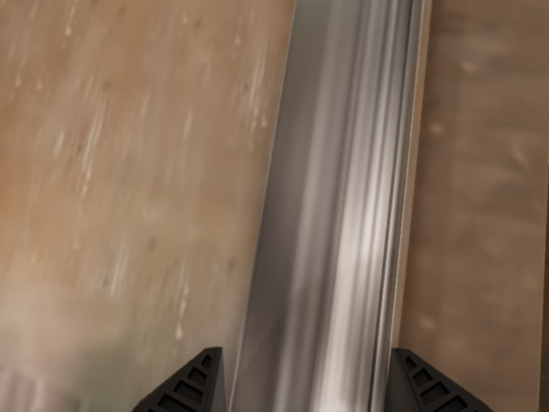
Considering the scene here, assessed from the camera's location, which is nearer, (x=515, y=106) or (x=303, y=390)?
(x=303, y=390)

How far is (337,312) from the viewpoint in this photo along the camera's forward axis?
0.398ft

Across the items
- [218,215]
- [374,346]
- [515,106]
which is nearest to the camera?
[374,346]

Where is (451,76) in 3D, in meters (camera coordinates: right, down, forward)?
(0.076, -0.055, 0.185)

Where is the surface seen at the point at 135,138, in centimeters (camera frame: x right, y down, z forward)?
(-5.3, -2.6, 16.3)

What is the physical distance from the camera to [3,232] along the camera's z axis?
6.05 inches

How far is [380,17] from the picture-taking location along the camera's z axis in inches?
5.49

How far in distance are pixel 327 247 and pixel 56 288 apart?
0.097 meters

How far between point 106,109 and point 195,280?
2.90 inches

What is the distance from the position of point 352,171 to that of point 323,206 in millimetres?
14

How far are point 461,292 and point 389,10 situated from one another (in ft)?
0.348

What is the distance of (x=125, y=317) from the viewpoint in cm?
15.0

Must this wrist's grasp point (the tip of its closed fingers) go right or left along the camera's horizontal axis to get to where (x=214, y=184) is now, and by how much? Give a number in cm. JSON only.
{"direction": "left", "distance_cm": 3.0}

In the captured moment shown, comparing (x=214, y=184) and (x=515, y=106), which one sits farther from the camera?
(x=515, y=106)

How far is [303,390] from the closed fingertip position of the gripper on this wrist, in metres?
0.003

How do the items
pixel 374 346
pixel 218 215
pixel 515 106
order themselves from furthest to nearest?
1. pixel 515 106
2. pixel 218 215
3. pixel 374 346

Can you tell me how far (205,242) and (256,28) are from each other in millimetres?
89

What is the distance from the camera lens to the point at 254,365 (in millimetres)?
120

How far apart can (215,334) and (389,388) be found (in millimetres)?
64

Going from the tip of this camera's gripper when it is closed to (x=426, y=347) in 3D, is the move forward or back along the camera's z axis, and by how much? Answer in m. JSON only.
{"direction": "forward", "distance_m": 0.047}

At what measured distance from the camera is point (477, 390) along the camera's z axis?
16.0cm

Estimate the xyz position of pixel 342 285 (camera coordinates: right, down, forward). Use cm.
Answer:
(1.9, 2.2, 12.3)

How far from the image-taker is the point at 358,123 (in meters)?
0.132

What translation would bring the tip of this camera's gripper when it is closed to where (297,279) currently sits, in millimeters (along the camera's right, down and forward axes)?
(-2, -26, 8)

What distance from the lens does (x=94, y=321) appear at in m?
0.149

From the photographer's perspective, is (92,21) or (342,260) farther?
(92,21)

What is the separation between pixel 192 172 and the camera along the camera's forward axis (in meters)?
0.162
